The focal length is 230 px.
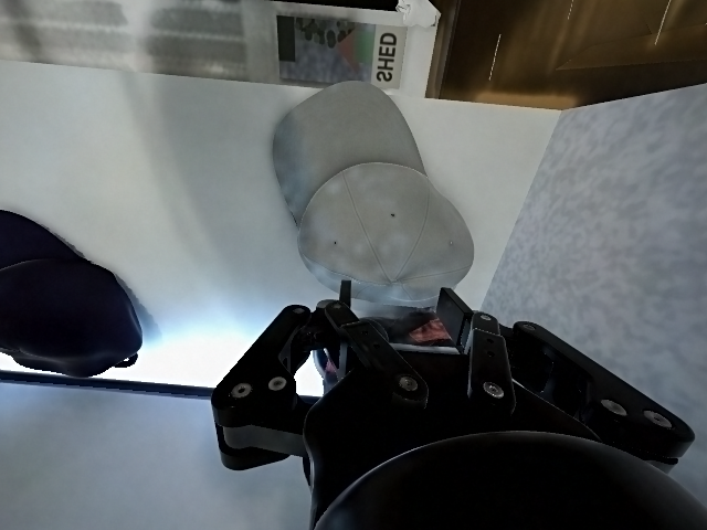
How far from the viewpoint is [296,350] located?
4.45 inches

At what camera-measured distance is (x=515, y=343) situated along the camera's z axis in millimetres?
112

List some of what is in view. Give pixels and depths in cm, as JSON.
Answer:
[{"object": "grey cap", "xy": [326, 150], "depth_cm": 23.4}]

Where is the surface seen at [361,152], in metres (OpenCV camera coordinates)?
(0.008, -0.115, 0.235)

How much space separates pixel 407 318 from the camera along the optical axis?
0.33 m

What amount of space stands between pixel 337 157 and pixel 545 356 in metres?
0.23

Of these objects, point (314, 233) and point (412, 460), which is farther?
point (314, 233)

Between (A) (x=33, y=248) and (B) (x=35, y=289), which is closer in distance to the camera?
(B) (x=35, y=289)

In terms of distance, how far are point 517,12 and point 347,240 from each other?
0.35 metres

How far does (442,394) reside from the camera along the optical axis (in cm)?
7.3

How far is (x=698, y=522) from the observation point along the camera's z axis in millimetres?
27

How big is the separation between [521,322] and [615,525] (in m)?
0.11

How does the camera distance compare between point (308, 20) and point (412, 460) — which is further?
point (308, 20)

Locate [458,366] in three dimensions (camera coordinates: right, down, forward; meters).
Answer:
(0.040, 0.038, 0.086)

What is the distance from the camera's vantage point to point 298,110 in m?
0.23

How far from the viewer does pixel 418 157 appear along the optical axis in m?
0.25

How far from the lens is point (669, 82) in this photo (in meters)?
0.30

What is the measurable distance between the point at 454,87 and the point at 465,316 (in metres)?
0.34
